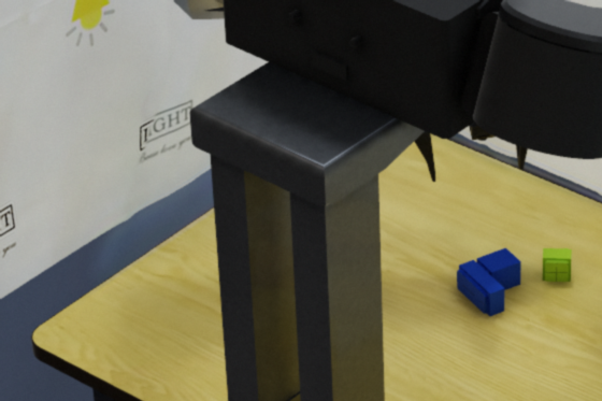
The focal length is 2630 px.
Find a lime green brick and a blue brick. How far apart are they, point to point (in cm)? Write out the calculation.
Lime green brick: at (561, 265), depth ≈ 293.0 cm
Blue brick: at (505, 272), depth ≈ 292.3 cm
Difference in the image plane ≈ 6.3 cm
Depth difference = 293.0 − 292.3 = 0.7 cm
Distance = √(difference in the image plane² + depth difference²) = √(6.3² + 0.7²) = 6.3 cm
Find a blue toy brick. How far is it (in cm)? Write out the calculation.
Position in the image: (471, 283)
Edges: (459, 268), (504, 309)
Apparent size = √((504 − 459)² + (309 − 268)²) = 61 px
True size ≈ 7.0 cm
Depth = focal length × true size ÷ apparent size = 2630 × 7.0 ÷ 61 = 301.8 cm
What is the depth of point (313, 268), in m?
2.28
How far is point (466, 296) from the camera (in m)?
2.92
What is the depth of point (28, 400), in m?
3.05
